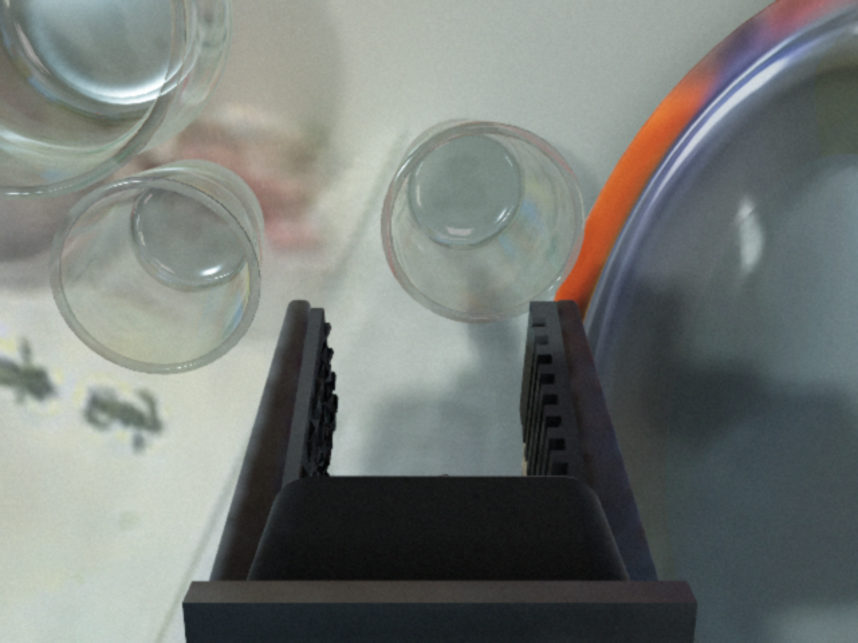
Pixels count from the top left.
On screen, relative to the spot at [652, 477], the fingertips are higher.
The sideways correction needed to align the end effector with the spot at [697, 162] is 8 cm to the right.
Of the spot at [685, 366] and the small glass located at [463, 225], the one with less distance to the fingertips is the small glass located at [463, 225].
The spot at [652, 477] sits 18 cm from the gripper's fingertips.
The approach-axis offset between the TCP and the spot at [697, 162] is 12 cm.
